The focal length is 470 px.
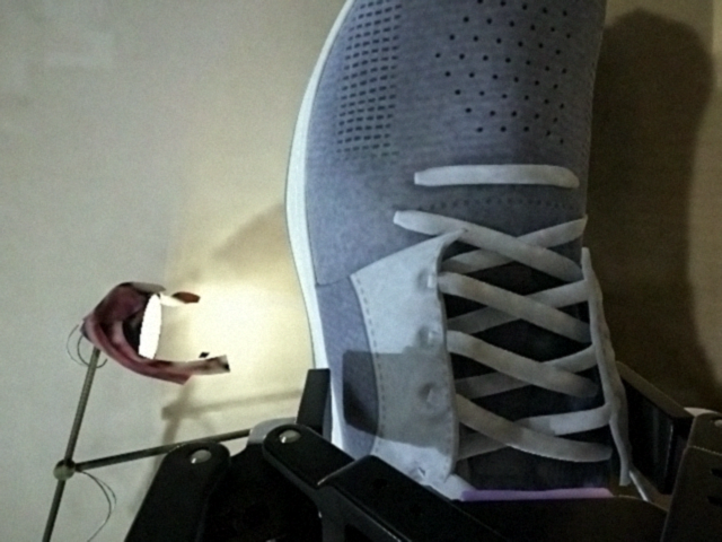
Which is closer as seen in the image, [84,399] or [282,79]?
[84,399]

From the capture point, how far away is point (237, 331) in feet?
5.313

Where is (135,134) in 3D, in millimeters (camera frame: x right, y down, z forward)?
(-677, -409, 1405)

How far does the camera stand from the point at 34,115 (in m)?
1.301

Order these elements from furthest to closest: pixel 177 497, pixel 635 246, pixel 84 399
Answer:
pixel 84 399
pixel 635 246
pixel 177 497

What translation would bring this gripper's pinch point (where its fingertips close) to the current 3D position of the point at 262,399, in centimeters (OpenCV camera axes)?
(-39.1, 42.8, 152.9)

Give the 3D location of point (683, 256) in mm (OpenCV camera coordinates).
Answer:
(102, -4, 148)

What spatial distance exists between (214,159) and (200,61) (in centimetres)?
29.6

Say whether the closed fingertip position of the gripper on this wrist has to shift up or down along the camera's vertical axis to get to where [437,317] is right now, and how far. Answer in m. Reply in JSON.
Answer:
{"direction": "up", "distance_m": 0.024}

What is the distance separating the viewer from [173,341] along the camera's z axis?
1541 millimetres

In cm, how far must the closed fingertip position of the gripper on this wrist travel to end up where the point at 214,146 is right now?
148.9

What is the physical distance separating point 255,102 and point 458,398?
5.141ft

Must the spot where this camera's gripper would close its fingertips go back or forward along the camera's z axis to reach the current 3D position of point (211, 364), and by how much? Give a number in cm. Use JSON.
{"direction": "forward", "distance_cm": 113.5}

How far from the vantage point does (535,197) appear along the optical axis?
132 millimetres

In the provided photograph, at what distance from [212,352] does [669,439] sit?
1610mm

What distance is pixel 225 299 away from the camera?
1586mm

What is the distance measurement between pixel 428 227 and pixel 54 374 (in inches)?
64.34

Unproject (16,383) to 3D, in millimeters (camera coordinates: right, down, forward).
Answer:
(-1021, 332, 1383)

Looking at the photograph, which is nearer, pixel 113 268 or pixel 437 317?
pixel 437 317

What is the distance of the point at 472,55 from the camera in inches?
5.05

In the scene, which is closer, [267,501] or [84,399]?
[267,501]

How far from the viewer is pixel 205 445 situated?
0.103 metres

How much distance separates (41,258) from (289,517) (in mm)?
1556

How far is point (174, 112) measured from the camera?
1437mm

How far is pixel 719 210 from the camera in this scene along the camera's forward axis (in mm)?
137

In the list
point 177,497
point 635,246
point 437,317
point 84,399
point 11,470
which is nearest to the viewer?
point 177,497
